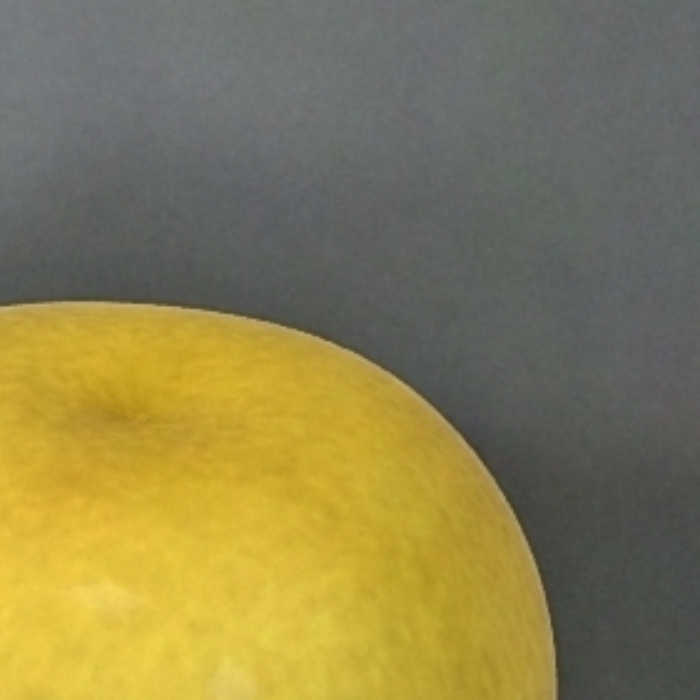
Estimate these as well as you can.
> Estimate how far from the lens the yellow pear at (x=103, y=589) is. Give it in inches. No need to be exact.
5 inches
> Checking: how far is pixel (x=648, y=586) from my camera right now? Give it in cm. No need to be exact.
19 centimeters
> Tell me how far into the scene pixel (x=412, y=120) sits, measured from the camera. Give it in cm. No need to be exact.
19 centimeters
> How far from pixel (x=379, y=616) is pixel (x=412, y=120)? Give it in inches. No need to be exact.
3 inches
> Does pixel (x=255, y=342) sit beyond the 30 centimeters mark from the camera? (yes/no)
no
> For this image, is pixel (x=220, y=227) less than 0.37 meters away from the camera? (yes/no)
yes
